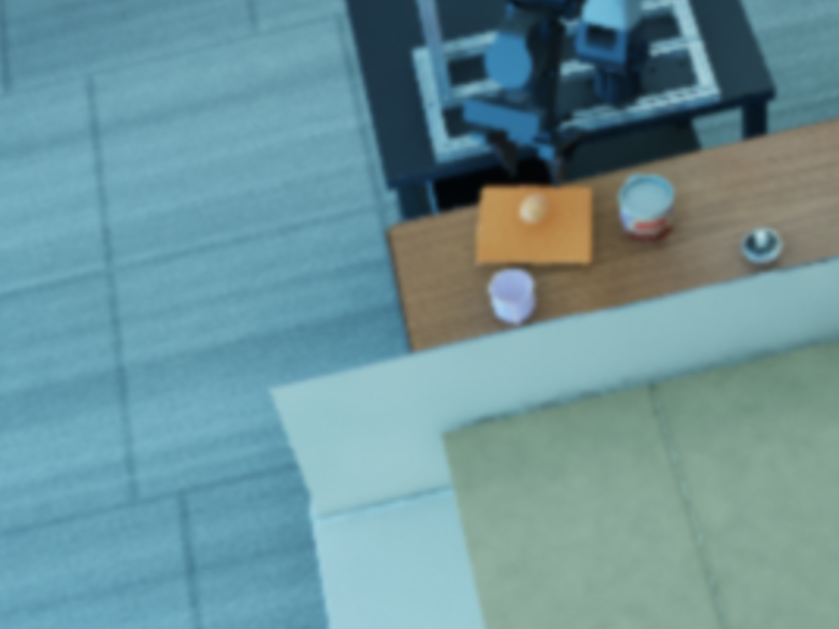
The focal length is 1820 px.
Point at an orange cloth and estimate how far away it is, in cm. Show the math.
Pixel: (499, 220)
Edges: (475, 225), (591, 225)
Span in the image = 591 - 475 = 116 px
Real span ≈ 14.6 cm
Distance = focal length · real span / span in the image = 1820 · 14.6 / 116 = 229.1 cm
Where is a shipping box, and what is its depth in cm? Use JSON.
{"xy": [671, 521], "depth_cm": 200.7}
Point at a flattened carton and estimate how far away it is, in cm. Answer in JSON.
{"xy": [405, 402], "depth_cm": 206.0}
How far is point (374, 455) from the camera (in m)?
2.139
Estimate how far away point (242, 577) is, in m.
2.889
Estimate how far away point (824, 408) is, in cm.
205.6
